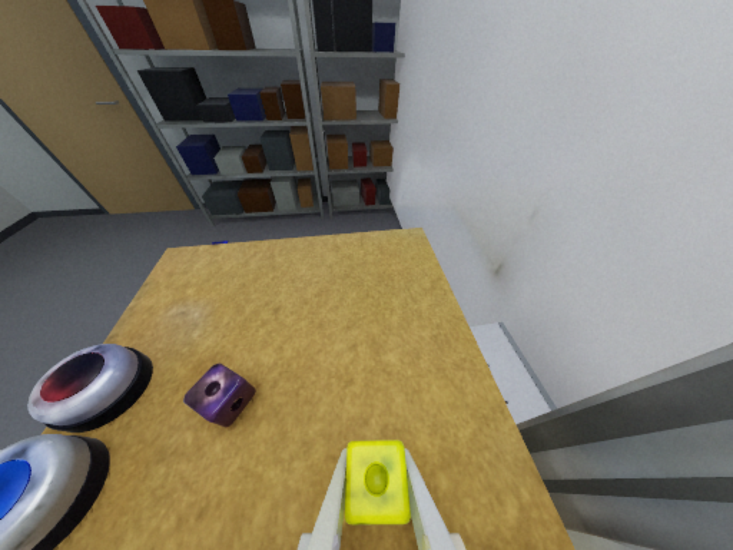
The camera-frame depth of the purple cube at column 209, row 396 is 0.186 m.
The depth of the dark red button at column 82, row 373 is 0.187 m.
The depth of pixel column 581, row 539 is 0.205 m.
